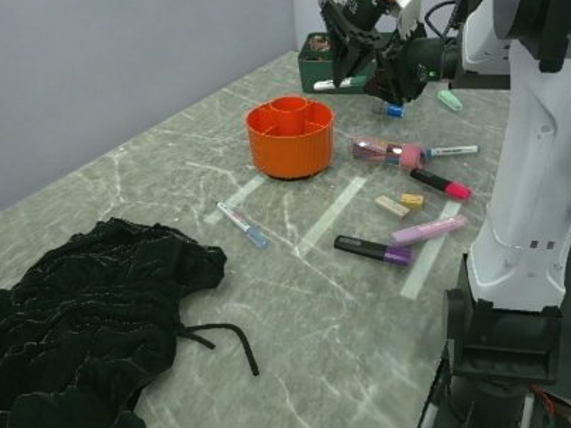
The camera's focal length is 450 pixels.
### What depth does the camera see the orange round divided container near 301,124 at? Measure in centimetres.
73.7 cm

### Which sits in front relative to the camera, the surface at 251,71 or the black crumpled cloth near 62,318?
the black crumpled cloth near 62,318

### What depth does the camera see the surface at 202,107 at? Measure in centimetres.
103.8 cm

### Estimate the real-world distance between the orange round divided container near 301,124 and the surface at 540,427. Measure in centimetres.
52.1 cm

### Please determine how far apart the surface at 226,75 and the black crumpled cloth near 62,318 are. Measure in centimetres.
78.6 cm

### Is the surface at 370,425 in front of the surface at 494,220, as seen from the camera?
no

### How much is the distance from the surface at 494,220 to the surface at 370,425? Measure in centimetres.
23.9 cm

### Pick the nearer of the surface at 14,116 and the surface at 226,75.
the surface at 14,116

